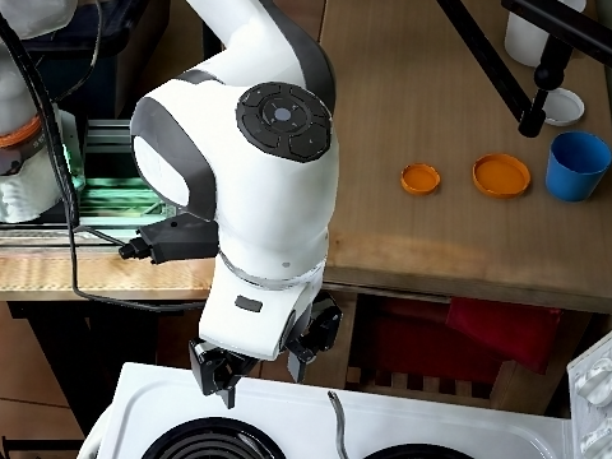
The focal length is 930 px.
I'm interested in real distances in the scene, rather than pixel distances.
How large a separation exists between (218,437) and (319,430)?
0.410ft

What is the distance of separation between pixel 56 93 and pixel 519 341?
2.663ft

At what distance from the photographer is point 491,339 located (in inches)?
56.90

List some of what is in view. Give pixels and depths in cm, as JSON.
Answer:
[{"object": "blue cup", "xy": [574, 157], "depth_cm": 148.2}, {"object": "shallow orange container", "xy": [492, 181], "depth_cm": 147.5}, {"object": "small orange container", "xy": [412, 176], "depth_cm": 147.6}]

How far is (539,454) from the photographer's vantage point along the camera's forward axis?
1134mm

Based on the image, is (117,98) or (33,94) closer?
(33,94)

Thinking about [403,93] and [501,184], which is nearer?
[501,184]

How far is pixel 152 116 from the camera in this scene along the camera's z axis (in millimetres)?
688

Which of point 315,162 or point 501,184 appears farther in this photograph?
point 501,184

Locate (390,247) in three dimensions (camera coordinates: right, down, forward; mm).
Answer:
(126, 28, 1386)

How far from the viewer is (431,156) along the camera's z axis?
1.511 m

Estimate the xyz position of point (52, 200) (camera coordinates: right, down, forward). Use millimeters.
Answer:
(-361, -41, 1312)

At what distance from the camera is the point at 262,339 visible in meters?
0.699

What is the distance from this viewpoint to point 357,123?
1.554m

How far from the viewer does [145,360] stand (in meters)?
2.085

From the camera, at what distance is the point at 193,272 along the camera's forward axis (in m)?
1.330

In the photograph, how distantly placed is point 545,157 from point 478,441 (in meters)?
0.561

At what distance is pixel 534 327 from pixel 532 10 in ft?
1.679
